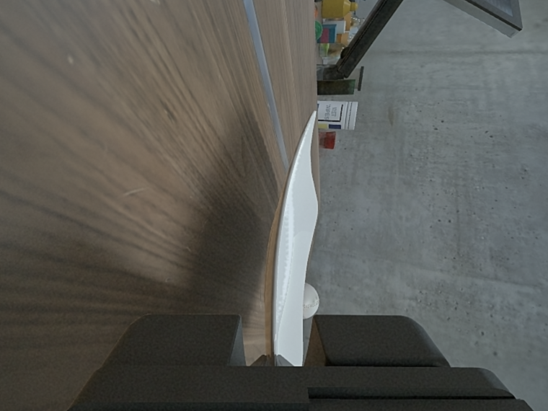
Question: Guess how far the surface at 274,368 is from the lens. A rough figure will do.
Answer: 4 cm

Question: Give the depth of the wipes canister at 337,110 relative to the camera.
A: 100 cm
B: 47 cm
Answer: A

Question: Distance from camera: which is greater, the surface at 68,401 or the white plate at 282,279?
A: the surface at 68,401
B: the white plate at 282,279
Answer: B

